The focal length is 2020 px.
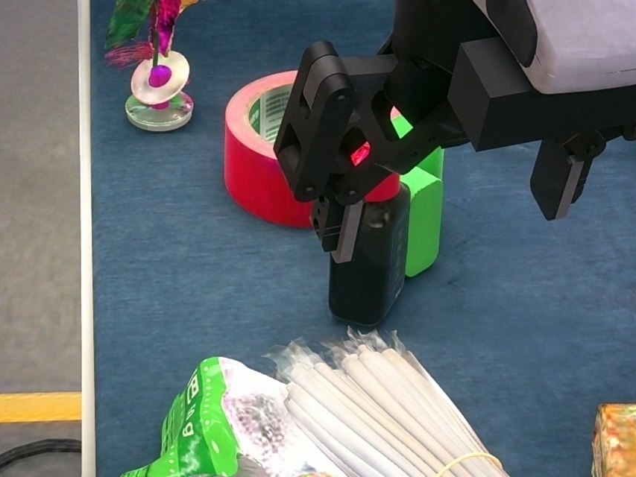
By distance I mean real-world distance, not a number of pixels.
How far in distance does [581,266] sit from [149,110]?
28.7cm

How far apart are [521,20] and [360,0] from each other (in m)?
0.749

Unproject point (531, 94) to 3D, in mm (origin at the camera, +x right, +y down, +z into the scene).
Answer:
(67, -45, 637)

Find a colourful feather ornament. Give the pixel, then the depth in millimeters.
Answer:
(155, 103), 1221 millimeters

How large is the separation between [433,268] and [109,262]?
0.180 metres

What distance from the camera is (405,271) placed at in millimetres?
1111

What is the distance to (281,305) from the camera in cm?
109.7

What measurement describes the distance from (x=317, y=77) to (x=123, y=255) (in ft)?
1.427

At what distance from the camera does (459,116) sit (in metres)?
0.657

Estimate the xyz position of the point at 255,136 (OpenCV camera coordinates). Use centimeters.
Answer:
(-3.6, -5.8, 115.2)

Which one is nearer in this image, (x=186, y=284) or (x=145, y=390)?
(x=145, y=390)

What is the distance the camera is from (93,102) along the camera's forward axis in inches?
49.70

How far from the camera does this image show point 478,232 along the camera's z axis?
1.157 m

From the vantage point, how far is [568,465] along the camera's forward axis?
1000 mm

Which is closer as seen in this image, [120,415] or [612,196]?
[120,415]

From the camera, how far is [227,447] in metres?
0.929

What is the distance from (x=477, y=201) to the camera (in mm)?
1182

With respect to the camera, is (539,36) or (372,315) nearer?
(539,36)
